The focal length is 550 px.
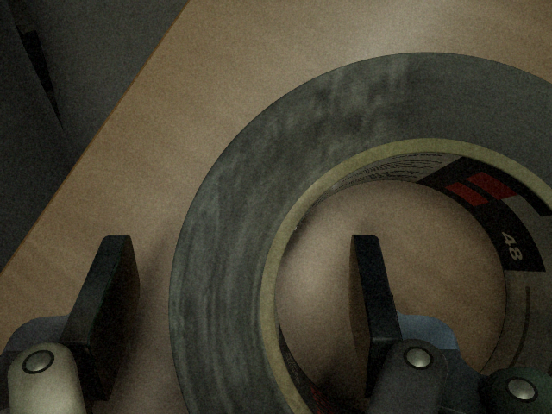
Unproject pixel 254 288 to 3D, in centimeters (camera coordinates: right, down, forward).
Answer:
(-0.5, 2.0, 13.3)

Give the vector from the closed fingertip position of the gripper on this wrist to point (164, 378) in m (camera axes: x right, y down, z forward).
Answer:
(-0.027, 0.043, 0.025)

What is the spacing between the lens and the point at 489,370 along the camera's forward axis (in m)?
0.174

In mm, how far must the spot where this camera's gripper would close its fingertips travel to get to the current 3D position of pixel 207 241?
22

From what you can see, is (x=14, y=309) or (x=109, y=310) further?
(x=14, y=309)

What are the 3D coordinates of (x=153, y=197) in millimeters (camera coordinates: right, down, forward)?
(-41, -3, 185)

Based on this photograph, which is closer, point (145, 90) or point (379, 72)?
point (379, 72)

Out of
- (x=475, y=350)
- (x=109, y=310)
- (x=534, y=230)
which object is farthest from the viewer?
(x=475, y=350)

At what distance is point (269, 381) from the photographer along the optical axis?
0.427 feet

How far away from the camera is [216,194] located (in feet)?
0.443

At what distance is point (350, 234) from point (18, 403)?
0.114 meters

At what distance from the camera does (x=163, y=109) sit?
187 millimetres

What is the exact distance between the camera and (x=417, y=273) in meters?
0.182

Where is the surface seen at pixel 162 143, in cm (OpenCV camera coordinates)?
(-3.9, -2.2, 18.6)

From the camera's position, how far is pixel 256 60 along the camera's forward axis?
0.620ft

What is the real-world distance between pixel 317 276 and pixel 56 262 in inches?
3.44

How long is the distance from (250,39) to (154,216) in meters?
0.069

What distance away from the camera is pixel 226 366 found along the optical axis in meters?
0.131

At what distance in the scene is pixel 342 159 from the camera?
0.446ft

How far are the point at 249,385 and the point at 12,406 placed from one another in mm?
52

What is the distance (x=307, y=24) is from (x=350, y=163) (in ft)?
0.250

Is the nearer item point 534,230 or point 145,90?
point 534,230

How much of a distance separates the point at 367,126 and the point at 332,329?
0.246ft

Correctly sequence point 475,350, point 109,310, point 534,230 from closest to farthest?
point 109,310 → point 534,230 → point 475,350

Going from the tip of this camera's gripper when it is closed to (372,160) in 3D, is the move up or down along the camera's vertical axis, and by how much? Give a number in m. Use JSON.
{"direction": "up", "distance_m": 0.024}

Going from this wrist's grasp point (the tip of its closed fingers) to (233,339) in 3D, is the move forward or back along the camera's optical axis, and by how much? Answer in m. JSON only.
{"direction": "back", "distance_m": 0.023}

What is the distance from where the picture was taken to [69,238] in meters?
0.183
